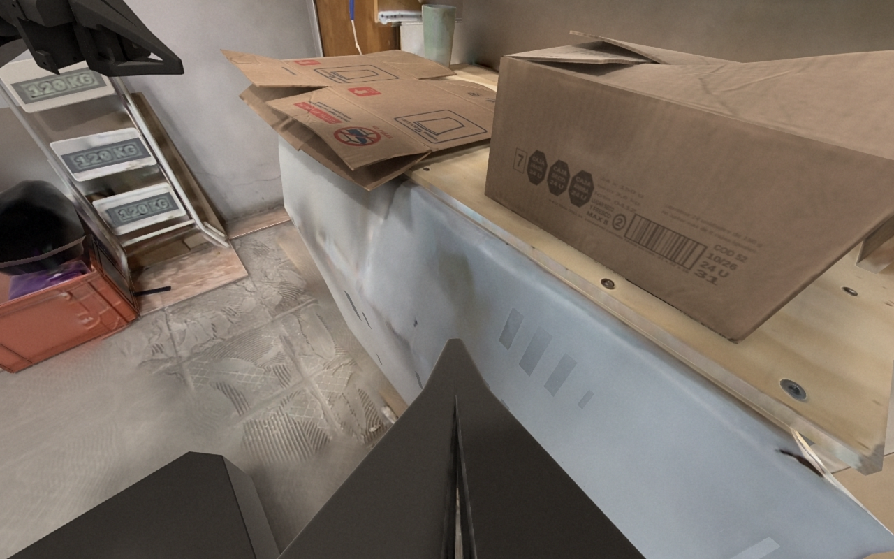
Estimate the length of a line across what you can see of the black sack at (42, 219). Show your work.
Real size ≈ 31.7 cm
Edges: (42, 180), (42, 270)
Size in the image = 270 - 180 = 90 px
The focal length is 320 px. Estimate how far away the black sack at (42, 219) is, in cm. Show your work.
Distance from the camera = focal length * real size / size in the image = 320 * 31.7 / 90 = 112.7 cm
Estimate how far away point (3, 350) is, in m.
1.161
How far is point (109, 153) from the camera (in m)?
1.314
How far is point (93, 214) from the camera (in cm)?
133.5
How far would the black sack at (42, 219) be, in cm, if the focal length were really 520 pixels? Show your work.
Distance from the camera = focal length * real size / size in the image = 520 * 31.7 / 90 = 183.2 cm
